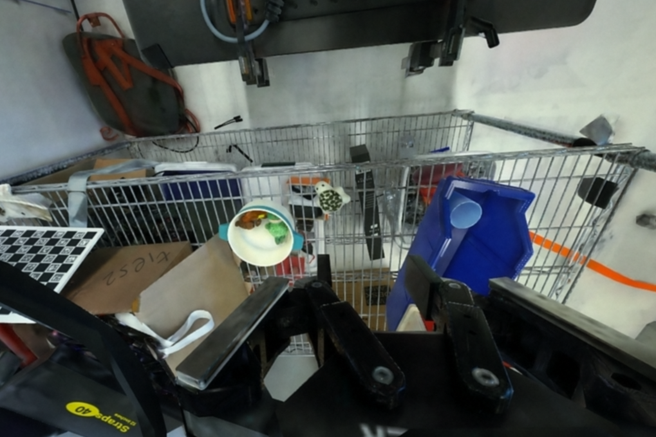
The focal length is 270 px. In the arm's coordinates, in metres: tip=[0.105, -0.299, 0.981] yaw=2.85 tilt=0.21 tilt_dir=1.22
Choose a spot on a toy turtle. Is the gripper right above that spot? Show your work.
Toy turtle: pixel (328, 201)
Going straight down, the gripper lands at: (331, 108)
Error right in the image ~ -0.020 m
Error up in the image ~ -0.091 m
Image right, in the arm's axes = (cos(yaw), sin(yaw)) = (cos(2.85), sin(2.85)) = (-0.958, 0.287)
Image up, in the arm's axes = (-sin(yaw), cos(yaw)) = (-0.287, -0.958)
Move = error right * image right + error up * image up = -0.020 * (-0.958, 0.287) + (-0.091) * (-0.287, -0.958) = (0.045, 0.081) m
Target = tip + move = (0.105, -0.299) + (0.045, 0.081) = (0.150, -0.218) m
Length of the move = sqrt(0.045**2 + 0.081**2) = 0.093 m
Lined up (within 0.02 m)? 0.093 >= 0.02, so no
